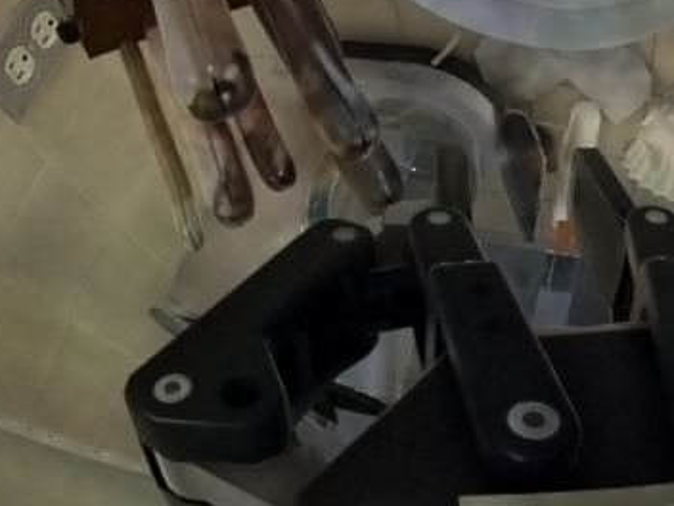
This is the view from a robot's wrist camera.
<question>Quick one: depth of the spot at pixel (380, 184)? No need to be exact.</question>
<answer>26cm.</answer>
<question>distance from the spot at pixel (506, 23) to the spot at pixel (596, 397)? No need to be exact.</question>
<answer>19cm.</answer>
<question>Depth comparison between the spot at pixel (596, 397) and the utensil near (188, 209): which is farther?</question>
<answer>The utensil near (188, 209).</answer>
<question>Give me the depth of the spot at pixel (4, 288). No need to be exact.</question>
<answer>51cm.</answer>
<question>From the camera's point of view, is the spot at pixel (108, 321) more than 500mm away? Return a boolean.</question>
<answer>True</answer>
